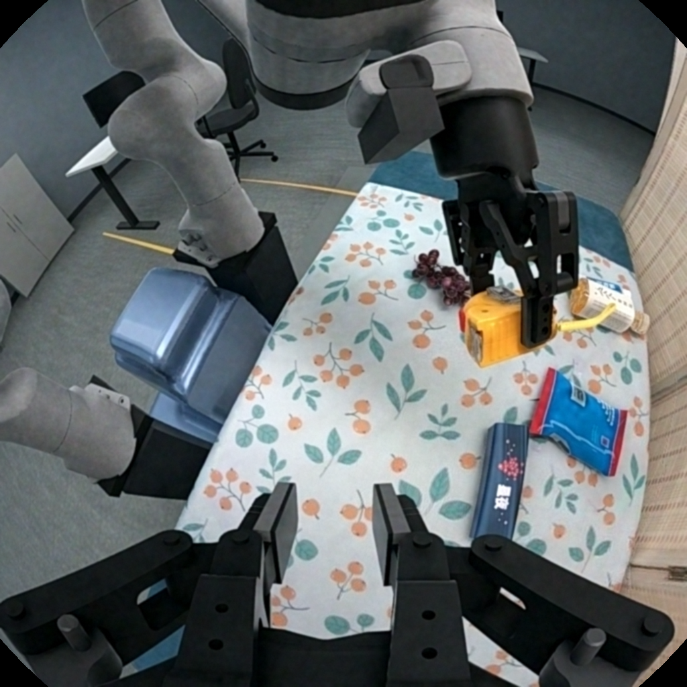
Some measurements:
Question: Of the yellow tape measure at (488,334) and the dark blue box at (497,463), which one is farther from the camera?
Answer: The dark blue box.

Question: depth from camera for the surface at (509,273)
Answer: 53.6 centimeters.

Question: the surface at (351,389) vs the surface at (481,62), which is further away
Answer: The surface at (351,389).

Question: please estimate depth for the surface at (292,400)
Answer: 46.9 centimeters.

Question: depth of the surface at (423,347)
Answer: 48.7 centimeters.

